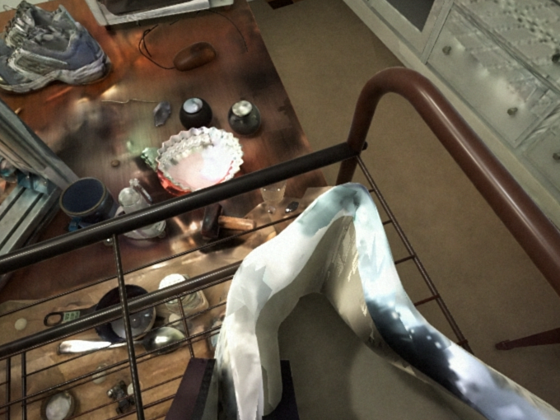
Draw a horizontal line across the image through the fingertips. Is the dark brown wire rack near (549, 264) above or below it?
above
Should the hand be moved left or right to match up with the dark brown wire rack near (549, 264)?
right
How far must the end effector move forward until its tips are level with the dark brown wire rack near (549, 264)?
4.5 cm
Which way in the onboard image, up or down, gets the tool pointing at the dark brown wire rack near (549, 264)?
up
